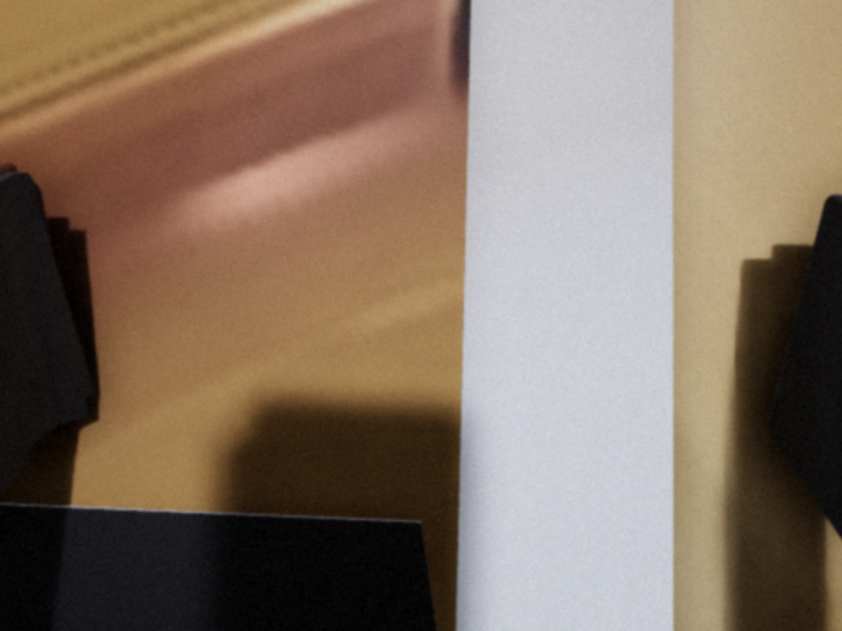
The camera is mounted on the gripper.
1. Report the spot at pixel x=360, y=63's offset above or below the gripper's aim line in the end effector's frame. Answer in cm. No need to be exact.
2 centimetres up
